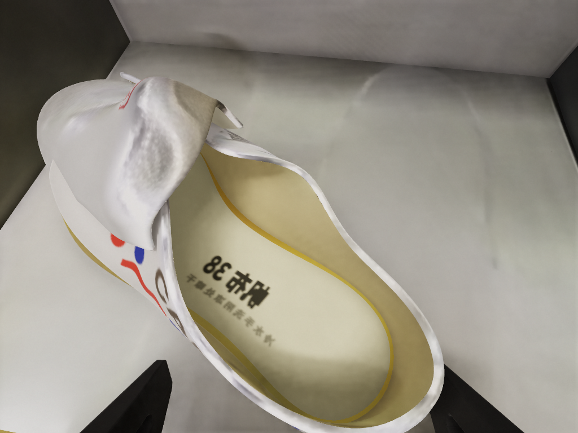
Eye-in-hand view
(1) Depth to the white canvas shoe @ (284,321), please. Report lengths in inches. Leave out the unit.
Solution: 5.3
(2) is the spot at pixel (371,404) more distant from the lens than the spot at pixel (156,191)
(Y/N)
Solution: Y
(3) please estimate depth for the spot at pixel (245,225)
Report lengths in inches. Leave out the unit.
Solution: 6.3
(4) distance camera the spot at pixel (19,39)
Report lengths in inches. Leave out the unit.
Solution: 7.1
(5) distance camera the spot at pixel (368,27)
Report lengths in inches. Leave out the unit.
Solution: 9.1
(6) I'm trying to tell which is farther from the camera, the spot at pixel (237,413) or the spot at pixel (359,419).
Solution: spot at pixel (237,413)
